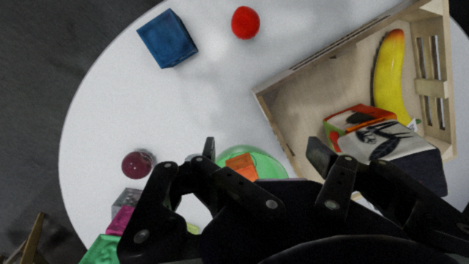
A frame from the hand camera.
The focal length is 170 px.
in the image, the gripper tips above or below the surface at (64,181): above
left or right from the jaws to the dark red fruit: left
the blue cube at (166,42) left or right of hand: left
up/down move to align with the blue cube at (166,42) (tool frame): 10 cm up
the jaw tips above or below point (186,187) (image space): above
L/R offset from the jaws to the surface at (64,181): 38 cm to the left
